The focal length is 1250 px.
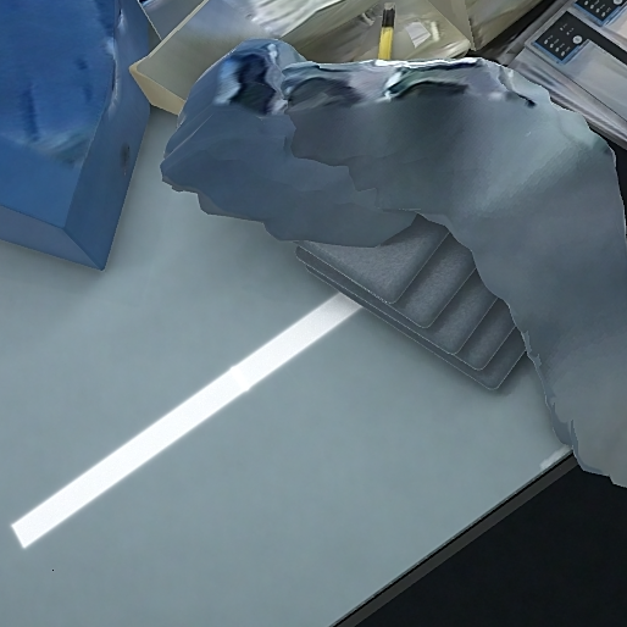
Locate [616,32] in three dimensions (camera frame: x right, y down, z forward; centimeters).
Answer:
(26.3, -24.4, 108.8)

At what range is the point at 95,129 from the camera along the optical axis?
108.8 cm

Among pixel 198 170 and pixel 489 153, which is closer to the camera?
pixel 489 153

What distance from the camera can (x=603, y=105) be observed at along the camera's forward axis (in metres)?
1.07

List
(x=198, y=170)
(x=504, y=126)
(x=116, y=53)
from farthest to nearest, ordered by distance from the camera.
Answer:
(x=116, y=53) > (x=198, y=170) > (x=504, y=126)

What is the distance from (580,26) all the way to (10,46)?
506 millimetres

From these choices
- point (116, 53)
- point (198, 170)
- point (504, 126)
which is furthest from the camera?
point (116, 53)

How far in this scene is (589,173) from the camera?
3.052ft

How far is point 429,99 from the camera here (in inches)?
37.69

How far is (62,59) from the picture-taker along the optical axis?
110.8 centimetres

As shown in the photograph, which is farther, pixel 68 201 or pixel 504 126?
pixel 68 201

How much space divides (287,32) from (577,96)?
0.26m

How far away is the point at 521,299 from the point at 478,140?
0.12 meters

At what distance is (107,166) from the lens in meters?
1.12

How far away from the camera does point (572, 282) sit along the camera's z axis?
93.5cm

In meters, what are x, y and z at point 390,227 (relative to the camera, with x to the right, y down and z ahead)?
(0.061, -0.068, 0.982)

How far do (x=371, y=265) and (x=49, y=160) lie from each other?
302 mm

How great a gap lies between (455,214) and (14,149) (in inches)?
15.47

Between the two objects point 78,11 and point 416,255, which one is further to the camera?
point 78,11

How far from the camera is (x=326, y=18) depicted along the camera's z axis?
1.06 meters

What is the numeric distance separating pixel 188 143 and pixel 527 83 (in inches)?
10.71

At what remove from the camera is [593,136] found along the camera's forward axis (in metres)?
0.94

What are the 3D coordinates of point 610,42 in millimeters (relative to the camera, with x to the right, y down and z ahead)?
(257, -235, 1085)
